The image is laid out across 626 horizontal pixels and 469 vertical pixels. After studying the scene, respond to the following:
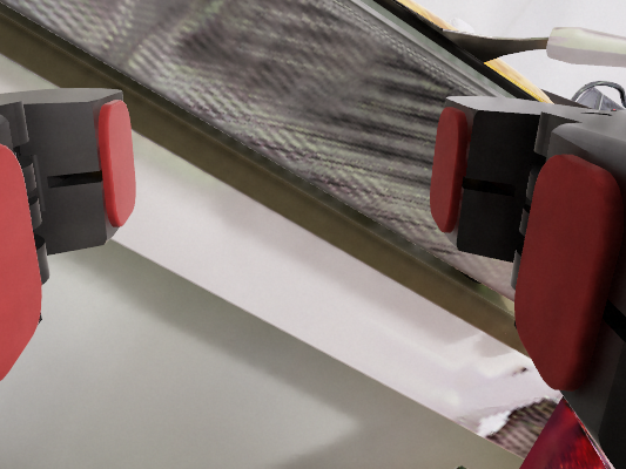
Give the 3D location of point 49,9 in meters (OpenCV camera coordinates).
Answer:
(-0.125, -0.107, 0.235)

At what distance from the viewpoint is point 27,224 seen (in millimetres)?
86

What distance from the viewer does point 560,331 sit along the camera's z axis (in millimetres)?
76

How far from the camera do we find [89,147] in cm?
12.5

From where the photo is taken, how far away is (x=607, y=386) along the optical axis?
6.7 centimetres

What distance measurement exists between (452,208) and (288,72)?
0.441 feet

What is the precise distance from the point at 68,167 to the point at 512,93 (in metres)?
0.228

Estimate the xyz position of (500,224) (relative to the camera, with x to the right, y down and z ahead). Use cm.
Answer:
(4.8, -0.3, 13.2)

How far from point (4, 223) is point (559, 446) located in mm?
369

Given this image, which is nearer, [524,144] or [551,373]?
[551,373]

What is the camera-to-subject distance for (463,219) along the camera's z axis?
0.448ft

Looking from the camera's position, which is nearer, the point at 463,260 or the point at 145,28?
the point at 145,28

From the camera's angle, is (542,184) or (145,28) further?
(145,28)

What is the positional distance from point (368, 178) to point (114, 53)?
0.140 metres

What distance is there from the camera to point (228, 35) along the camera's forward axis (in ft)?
0.771

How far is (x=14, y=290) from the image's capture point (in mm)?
80

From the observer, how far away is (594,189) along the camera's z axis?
0.068 metres
